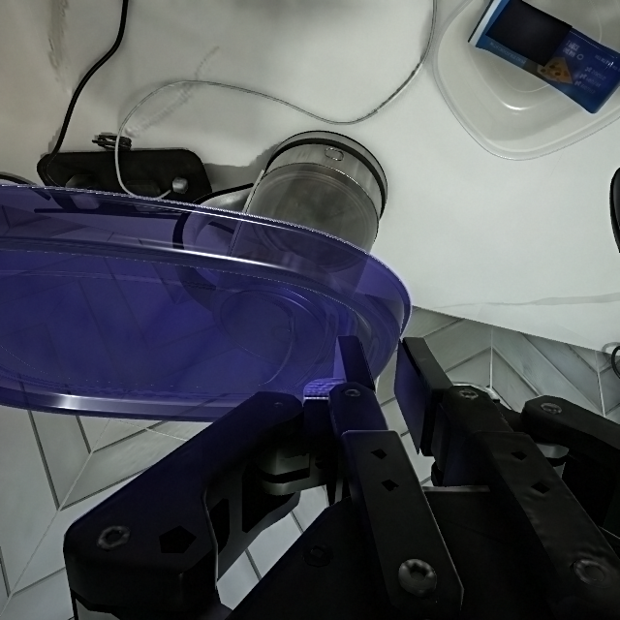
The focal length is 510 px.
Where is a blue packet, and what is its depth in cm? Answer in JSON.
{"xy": [582, 65], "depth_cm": 43.7}
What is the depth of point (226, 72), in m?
0.560
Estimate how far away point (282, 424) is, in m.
0.111
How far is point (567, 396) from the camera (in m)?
0.682
